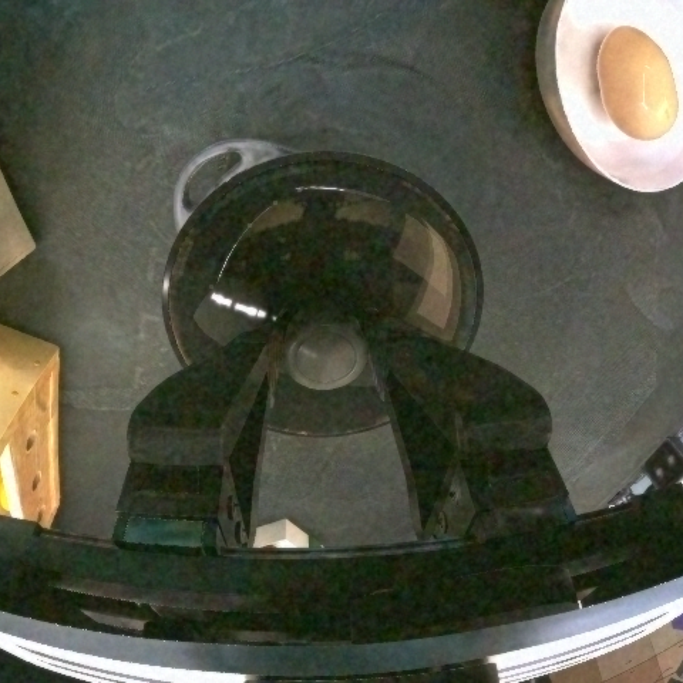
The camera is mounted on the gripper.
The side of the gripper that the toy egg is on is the right.
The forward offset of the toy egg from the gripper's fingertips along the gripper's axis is 5 cm.
